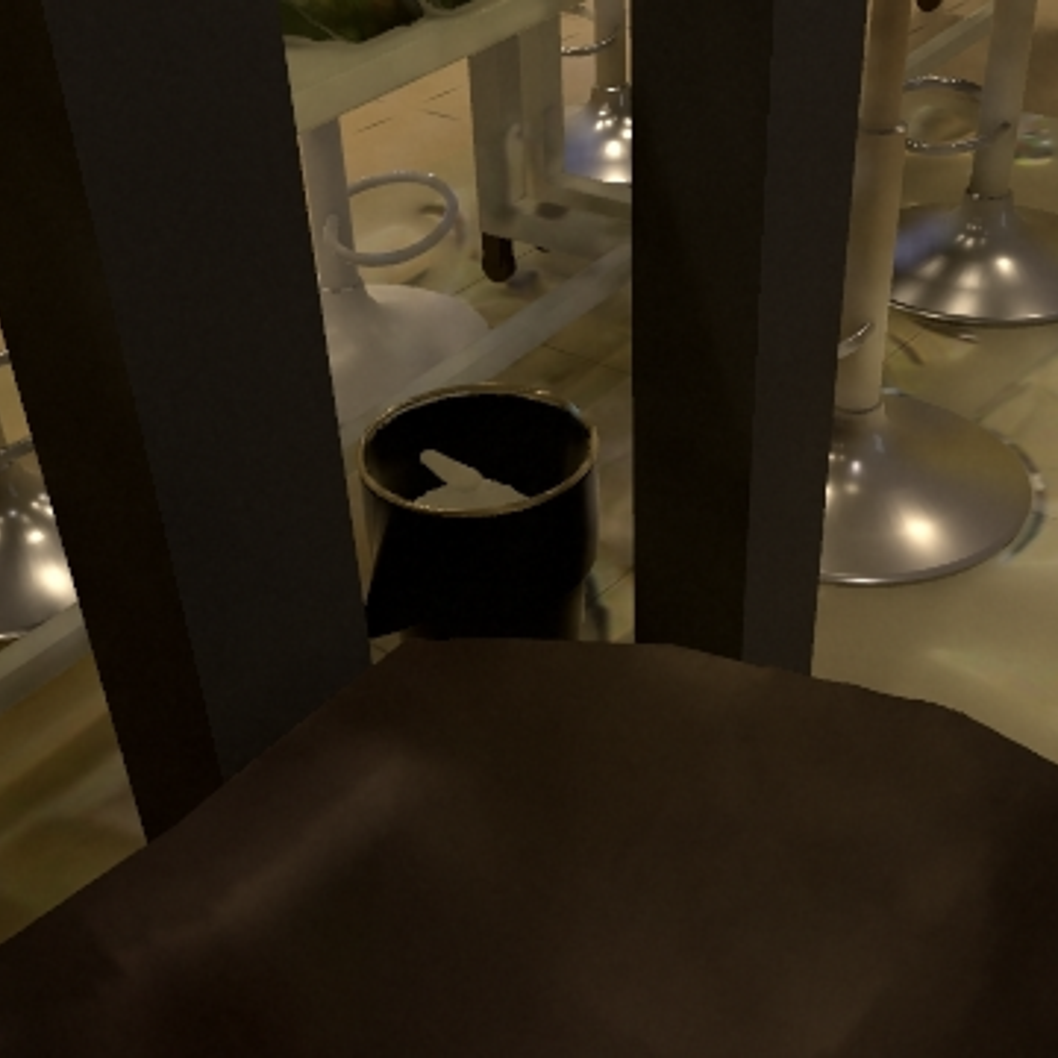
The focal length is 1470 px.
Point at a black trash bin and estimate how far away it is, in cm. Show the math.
Position in the image: (527, 509)
Edges: (361, 514), (598, 510)
Size in the image = √((598 - 361)² + (514 - 510)²) = 237 px
Actual size ≈ 21.2 cm
Distance from the camera = focal length · actual size / size in the image = 1470 · 21.2 / 237 = 131.5 cm
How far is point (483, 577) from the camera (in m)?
1.277
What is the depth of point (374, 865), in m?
0.705
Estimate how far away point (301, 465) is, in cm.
75.6
